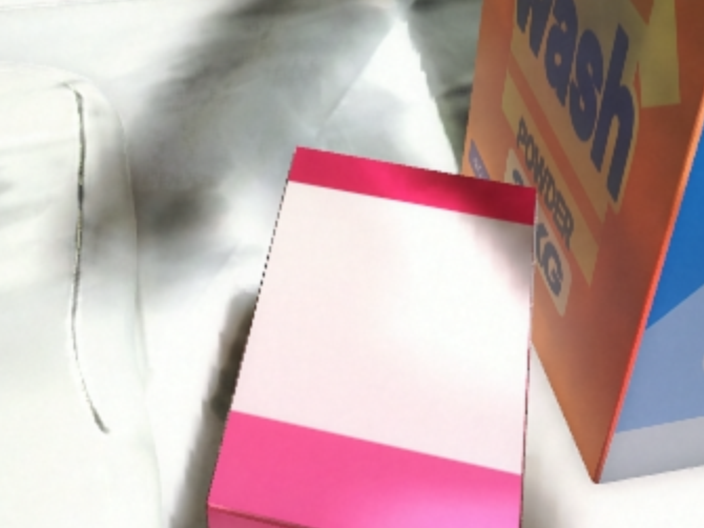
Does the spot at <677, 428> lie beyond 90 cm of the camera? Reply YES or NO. NO
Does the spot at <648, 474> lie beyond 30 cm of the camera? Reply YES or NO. YES
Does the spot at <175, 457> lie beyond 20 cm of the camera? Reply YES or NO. YES
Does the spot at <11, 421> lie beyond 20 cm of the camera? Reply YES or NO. YES
